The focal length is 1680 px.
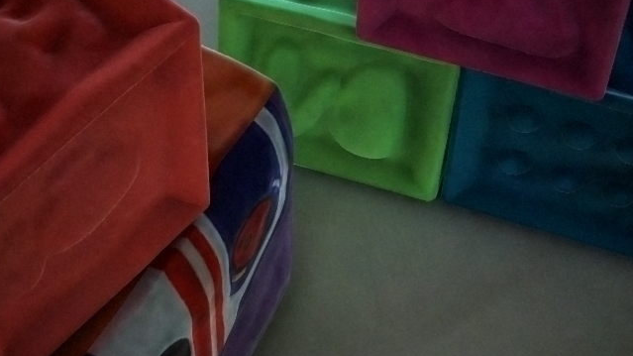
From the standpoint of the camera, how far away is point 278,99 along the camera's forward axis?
1.037ft

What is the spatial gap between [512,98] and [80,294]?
4.79 inches

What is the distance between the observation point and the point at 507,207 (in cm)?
39.3

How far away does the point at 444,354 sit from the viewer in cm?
37.7

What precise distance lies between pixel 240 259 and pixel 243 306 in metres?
0.022

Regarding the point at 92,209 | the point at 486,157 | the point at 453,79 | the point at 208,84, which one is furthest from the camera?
the point at 486,157

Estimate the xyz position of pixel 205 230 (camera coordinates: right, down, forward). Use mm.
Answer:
(-20, 9, 302)

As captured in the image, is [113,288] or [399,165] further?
[399,165]

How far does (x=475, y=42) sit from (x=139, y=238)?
0.312 feet

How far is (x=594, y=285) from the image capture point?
388mm

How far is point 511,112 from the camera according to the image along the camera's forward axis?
36.7 cm

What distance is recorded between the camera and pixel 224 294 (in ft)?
1.040

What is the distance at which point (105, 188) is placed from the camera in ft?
0.885

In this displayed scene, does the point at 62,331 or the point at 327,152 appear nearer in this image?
the point at 62,331

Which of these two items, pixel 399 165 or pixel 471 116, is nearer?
pixel 471 116

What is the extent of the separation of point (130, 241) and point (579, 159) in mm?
126

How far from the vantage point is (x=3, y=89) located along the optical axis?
9.87 inches

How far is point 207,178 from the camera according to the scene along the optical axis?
29.1cm

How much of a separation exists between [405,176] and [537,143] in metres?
0.036

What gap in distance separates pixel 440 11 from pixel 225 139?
61mm

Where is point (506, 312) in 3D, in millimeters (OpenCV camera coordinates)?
(43, 31, 383)

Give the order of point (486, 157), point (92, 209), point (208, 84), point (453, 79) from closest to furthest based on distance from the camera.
1. point (92, 209)
2. point (208, 84)
3. point (453, 79)
4. point (486, 157)

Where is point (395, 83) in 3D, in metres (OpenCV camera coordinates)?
(0.017, -0.021, 0.370)
